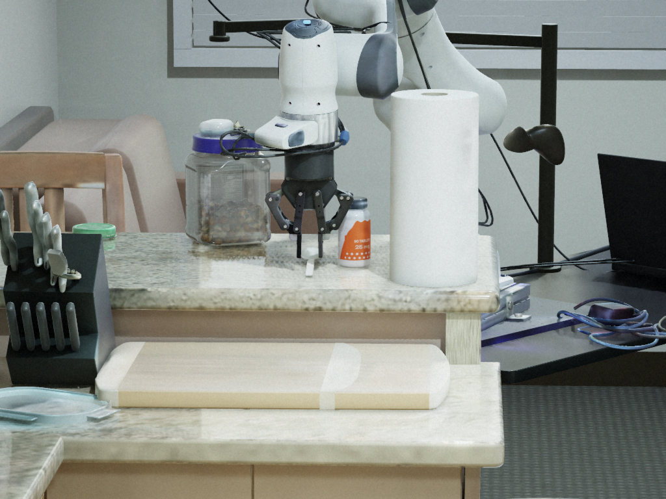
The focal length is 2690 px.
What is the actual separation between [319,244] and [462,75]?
66.5 centimetres

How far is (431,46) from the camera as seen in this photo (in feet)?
15.080

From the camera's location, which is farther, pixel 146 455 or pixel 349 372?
pixel 349 372

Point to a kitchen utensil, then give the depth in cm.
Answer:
(45,345), 379.2 cm

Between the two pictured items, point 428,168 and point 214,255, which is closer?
point 428,168

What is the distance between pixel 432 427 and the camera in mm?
3597

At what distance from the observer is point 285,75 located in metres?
4.009

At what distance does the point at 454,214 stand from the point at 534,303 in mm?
1039

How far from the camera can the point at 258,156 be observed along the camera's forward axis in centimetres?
399.7

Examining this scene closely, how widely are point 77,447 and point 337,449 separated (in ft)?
1.126

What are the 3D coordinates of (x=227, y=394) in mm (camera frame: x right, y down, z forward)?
(-145, 199, 3696)

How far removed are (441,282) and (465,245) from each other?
0.065 metres

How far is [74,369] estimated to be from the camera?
3813 mm

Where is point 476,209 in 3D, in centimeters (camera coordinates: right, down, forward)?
(21.3, -6.0, 401.0)

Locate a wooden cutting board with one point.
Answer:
[371, 379]

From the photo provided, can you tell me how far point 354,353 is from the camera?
3.932m

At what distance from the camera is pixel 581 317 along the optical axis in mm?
4758

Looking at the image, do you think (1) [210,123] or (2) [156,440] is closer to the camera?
(2) [156,440]

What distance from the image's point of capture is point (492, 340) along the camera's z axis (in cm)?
467.8

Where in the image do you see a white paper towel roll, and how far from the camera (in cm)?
[423, 226], 396.8 cm
